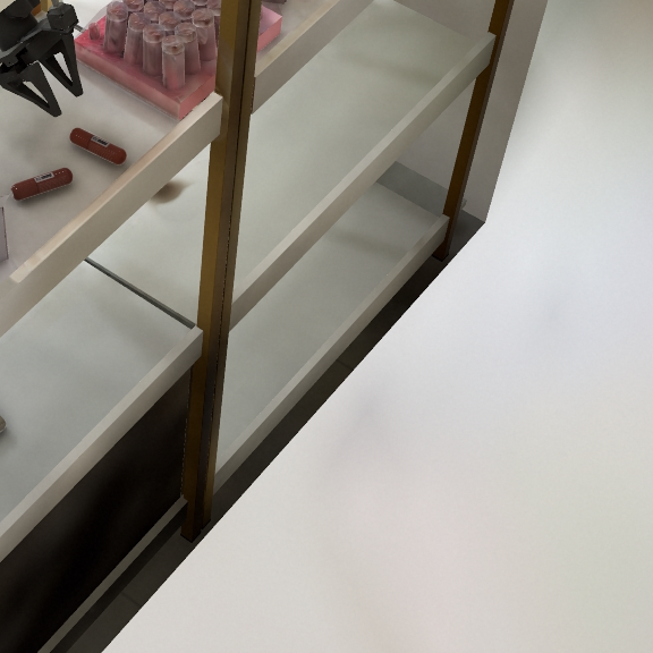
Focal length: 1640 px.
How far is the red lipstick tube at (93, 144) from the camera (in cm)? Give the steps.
True span ≈ 8.0 cm
Edge pixels: (70, 132), (125, 160)
Apparent span = √((125 − 70)² + (160 − 132)²) = 62 px
Depth = focal length × true span ÷ apparent span = 1640 × 8.0 ÷ 62 = 211.6 cm
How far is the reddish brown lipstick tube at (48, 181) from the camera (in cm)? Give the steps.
True span ≈ 8.0 cm
Edge pixels: (11, 194), (72, 173)
Apparent span = √((72 − 11)² + (194 − 173)²) = 65 px
Depth = focal length × true span ÷ apparent span = 1640 × 8.0 ÷ 65 = 201.8 cm
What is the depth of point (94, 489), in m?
2.44
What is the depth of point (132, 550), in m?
2.73
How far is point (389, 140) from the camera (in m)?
2.66
